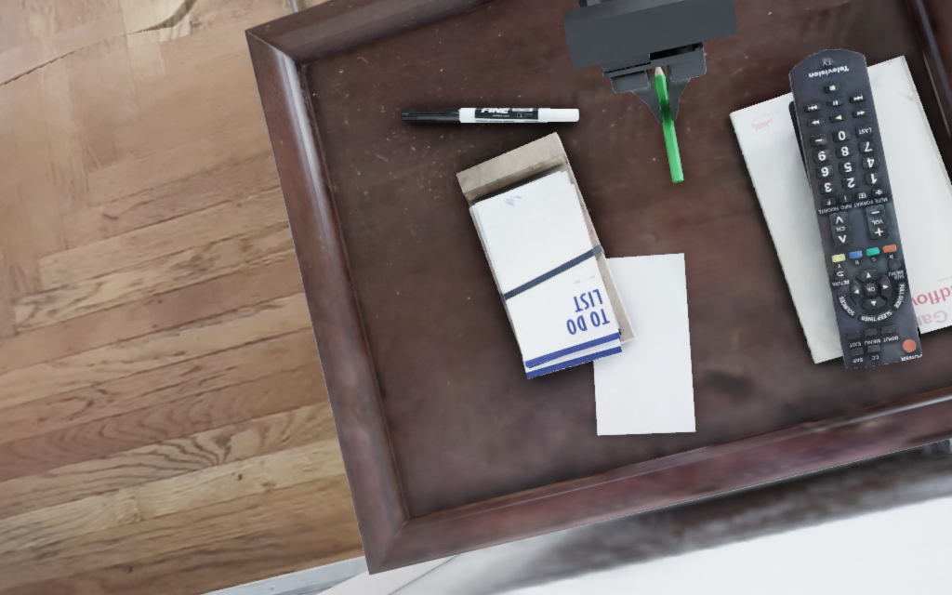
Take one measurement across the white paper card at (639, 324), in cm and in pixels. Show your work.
True size ≈ 12.7 cm
Edges: (636, 256), (646, 433)
Size in pixels = √((646 - 636)² + (433 - 256)²) = 177 px
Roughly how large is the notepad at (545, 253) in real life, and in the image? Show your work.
True size ≈ 16.5 cm
Edges: (510, 151), (583, 363)
Size in pixels = √((583 - 510)² + (363 - 151)²) = 224 px
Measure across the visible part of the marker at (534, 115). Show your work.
True size ≈ 9.0 cm
Edges: (459, 115), (579, 115)
Size in pixels = 579 - 459 = 120 px
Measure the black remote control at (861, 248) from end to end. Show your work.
True size ≈ 21.1 cm
Edges: (824, 50), (884, 364)
Size in pixels = √((884 - 824)² + (364 - 50)²) = 320 px
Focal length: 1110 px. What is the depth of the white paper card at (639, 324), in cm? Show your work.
Distance = focal length · true size / size in pixels = 1110 · 12.7 / 177 = 79.6 cm
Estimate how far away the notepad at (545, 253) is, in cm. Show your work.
Distance = focal length · true size / size in pixels = 1110 · 16.5 / 224 = 81.8 cm
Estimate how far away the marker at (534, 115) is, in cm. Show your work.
Distance = focal length · true size / size in pixels = 1110 · 9.0 / 120 = 83.2 cm
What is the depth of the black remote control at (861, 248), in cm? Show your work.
Distance = focal length · true size / size in pixels = 1110 · 21.1 / 320 = 73.2 cm
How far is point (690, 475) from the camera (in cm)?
76.6
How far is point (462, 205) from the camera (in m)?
0.843
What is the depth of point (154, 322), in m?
1.612
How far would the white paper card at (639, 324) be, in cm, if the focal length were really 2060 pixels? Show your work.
Distance = focal length · true size / size in pixels = 2060 · 12.7 / 177 = 147.8 cm
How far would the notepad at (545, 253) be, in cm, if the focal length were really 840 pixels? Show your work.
Distance = focal length · true size / size in pixels = 840 · 16.5 / 224 = 61.9 cm
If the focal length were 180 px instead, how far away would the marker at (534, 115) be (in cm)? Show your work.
Distance = focal length · true size / size in pixels = 180 · 9.0 / 120 = 13.5 cm
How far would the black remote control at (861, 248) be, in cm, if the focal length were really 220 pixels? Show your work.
Distance = focal length · true size / size in pixels = 220 · 21.1 / 320 = 14.5 cm
